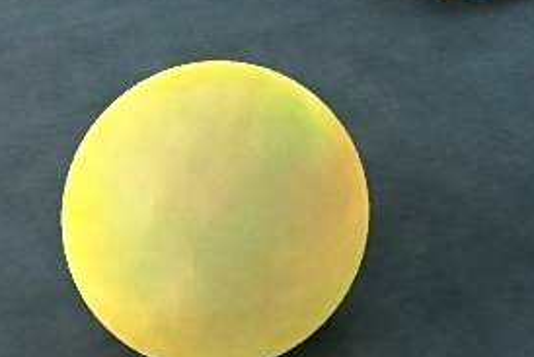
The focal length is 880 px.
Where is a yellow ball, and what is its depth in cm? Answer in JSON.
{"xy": [227, 209], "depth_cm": 15.7}
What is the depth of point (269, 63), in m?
0.30
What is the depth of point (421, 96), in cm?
28.2
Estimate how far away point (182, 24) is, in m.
0.33
